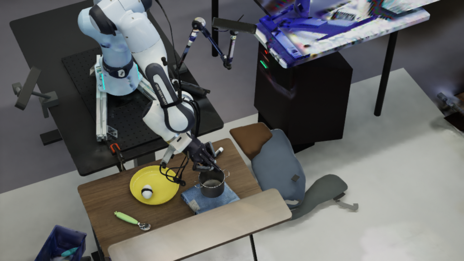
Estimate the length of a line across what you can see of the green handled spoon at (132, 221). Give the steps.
Actual size ≈ 14.3 cm
Edges: (114, 214), (149, 228)
Size in the image = √((149 - 114)² + (228 - 214)²) = 38 px
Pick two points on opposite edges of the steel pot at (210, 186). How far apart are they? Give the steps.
Actual size ≈ 9.8 cm
Edges: (198, 177), (224, 185)
Size in the image = √((224 - 198)² + (185 - 177)²) = 27 px
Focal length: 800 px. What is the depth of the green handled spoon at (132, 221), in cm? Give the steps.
Distance = focal length · actual size / size in the image = 800 · 14.3 / 38 = 301.1 cm
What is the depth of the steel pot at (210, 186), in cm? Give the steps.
Distance = focal length · actual size / size in the image = 800 · 9.8 / 27 = 290.4 cm
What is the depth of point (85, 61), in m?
3.419
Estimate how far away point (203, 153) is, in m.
2.875
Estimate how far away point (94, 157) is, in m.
3.059
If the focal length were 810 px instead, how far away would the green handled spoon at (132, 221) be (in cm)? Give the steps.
Distance = focal length · actual size / size in the image = 810 · 14.3 / 38 = 304.8 cm
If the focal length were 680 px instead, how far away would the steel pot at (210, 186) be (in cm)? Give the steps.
Distance = focal length · actual size / size in the image = 680 · 9.8 / 27 = 246.8 cm
